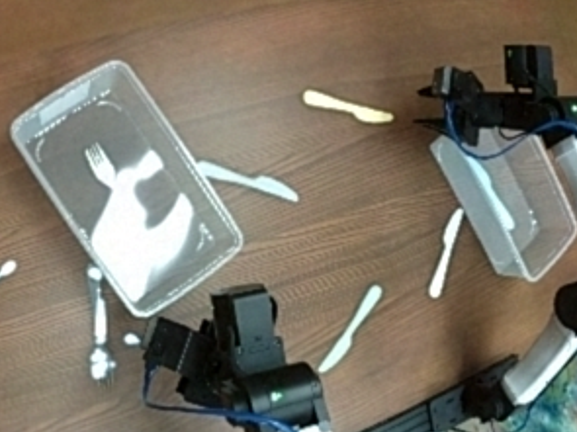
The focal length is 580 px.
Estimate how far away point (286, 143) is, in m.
0.901
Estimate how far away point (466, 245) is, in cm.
99.6
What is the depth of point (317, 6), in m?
0.915
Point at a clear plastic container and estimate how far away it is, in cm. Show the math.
Pixel: (71, 180)
Edges: (60, 89), (194, 285)
Apparent size = √((194 - 60)² + (285 - 89)²) = 237 px
Physical size ≈ 32.2 cm
Distance from the camera = focal length · physical size / apparent size = 580 · 32.2 / 237 = 78.8 cm
